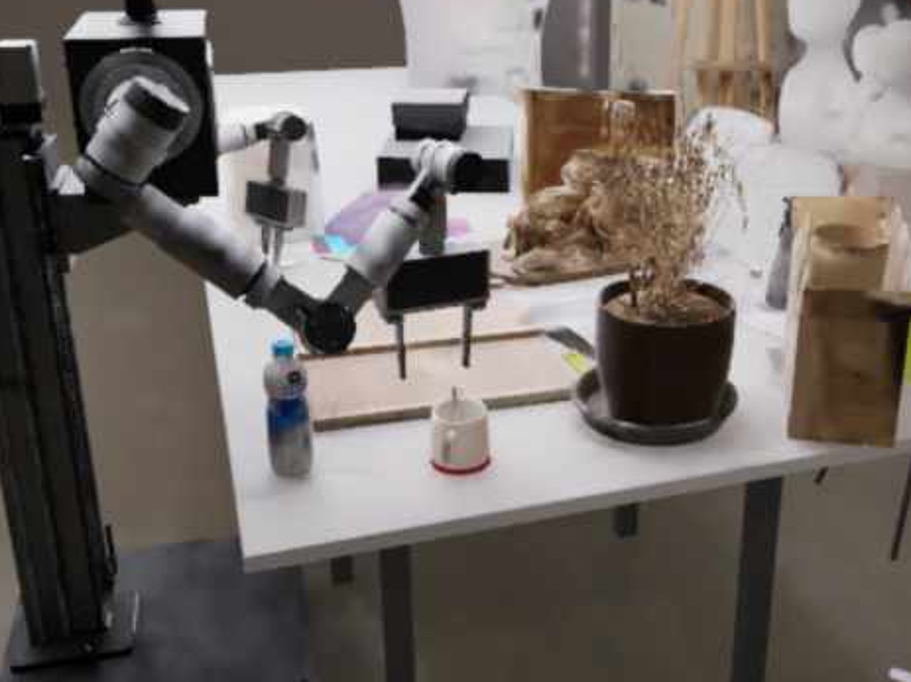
is the mug at (473,445) thinner than 0.2 m across
yep

